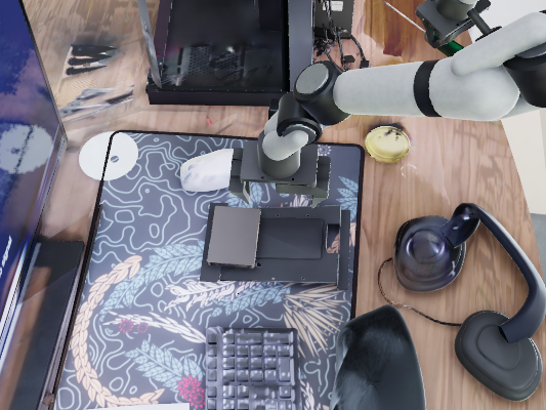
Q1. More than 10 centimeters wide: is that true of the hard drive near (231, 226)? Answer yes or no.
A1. no

